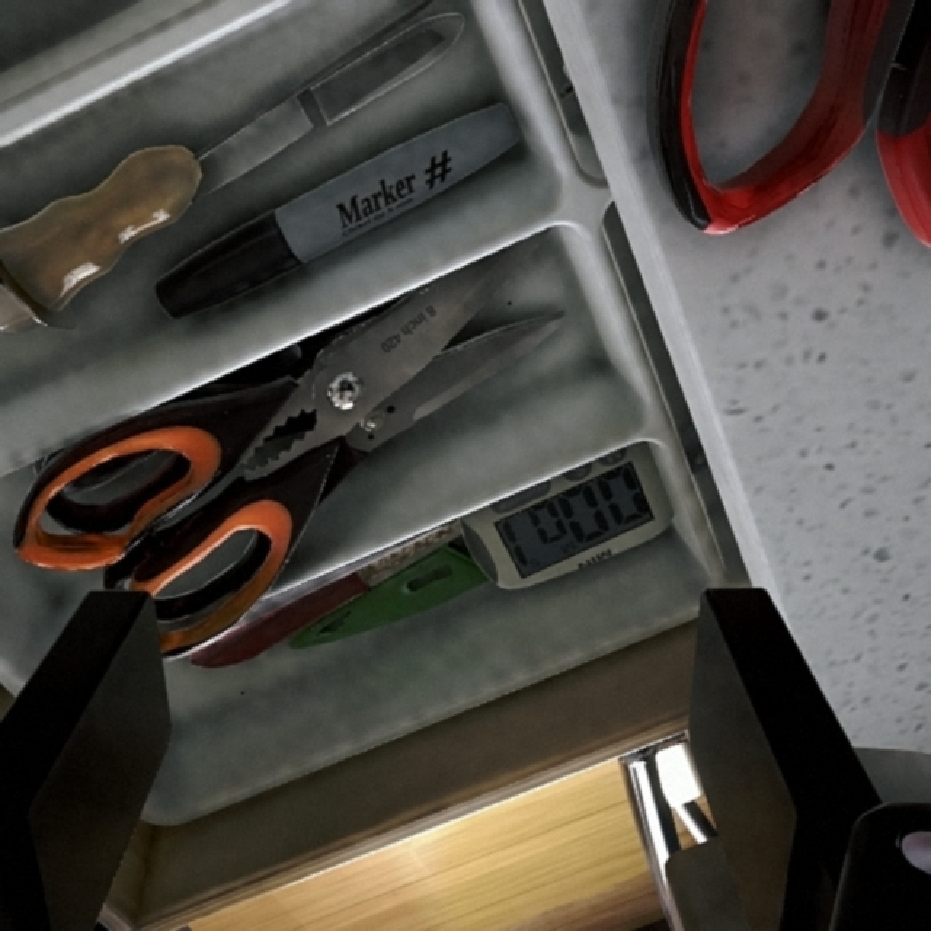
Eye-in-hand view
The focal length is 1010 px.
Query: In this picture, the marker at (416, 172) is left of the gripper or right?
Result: left
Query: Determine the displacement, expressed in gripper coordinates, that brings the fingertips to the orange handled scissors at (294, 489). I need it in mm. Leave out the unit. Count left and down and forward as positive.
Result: [58, 82, 230]
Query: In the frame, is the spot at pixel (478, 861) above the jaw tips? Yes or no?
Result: no
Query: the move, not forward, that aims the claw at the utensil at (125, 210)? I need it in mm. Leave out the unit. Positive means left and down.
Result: [105, -18]
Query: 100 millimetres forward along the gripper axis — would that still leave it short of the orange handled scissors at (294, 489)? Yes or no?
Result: yes
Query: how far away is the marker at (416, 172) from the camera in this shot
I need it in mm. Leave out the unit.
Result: 339
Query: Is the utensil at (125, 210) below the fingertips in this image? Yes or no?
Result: no
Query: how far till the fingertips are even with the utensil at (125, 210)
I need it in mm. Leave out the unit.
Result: 225
